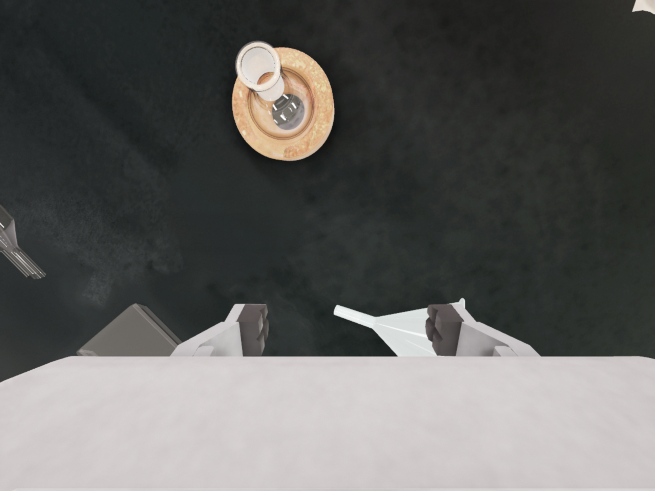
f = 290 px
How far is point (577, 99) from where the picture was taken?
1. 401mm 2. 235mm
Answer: 2. 235mm
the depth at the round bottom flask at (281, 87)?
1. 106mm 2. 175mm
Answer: 2. 175mm
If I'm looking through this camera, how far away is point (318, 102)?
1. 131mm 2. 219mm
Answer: 2. 219mm
